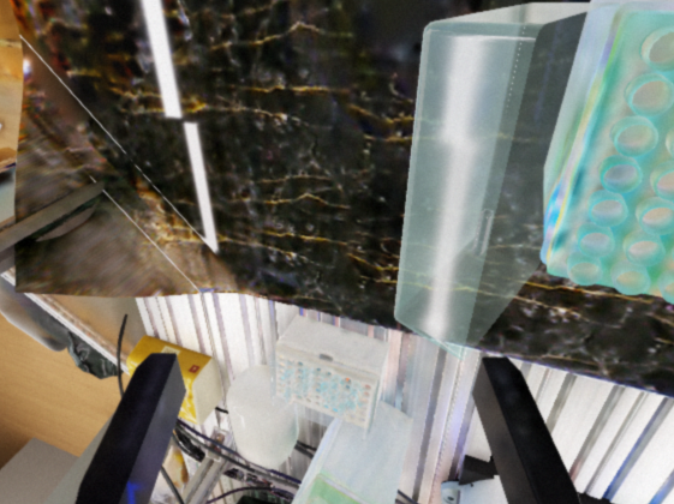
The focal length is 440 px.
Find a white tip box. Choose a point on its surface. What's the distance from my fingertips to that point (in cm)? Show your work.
Where the fingertips would meet: pixel (328, 376), depth ≈ 12.2 cm
White tip box: pixel (311, 364), depth ≈ 45.0 cm
Forward = object depth - fingertip depth = 45.0 - 12.2 = 32.8 cm
Right of the fingertips ≈ -1.7 cm
Down from the fingertips ≈ 9.1 cm
Total distance = √(forward² + right² + down²) = √(32.8² + (-1.7)² + 9.1²) = 34.1 cm
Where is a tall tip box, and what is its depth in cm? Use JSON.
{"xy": [340, 483], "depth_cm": 44.1}
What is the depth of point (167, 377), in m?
0.113
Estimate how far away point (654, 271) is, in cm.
20.1
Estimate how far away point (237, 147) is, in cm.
41.8
